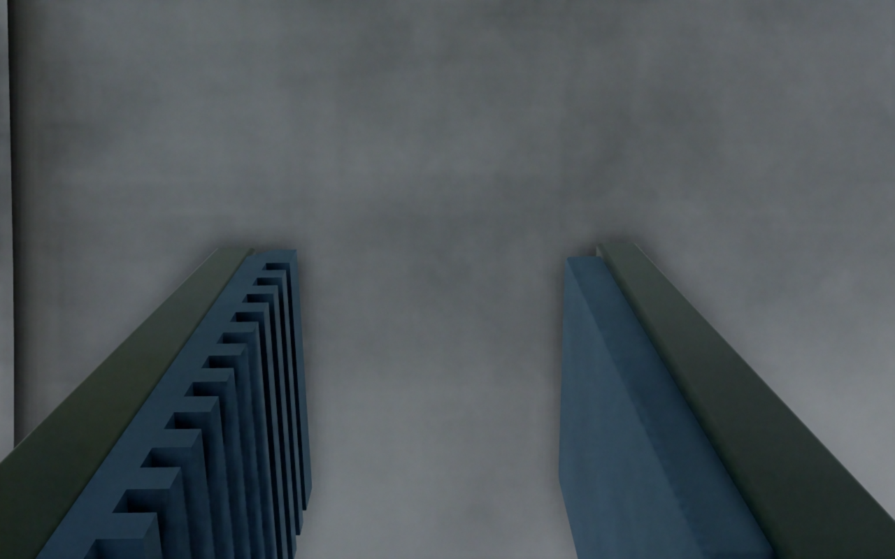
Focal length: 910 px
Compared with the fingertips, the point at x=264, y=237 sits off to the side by 19 millimetres left.
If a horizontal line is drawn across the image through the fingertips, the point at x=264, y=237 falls above it.
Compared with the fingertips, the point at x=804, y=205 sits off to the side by 42 millimetres right.
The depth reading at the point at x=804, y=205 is 103 millimetres.
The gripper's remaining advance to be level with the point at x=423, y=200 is 23 millimetres.
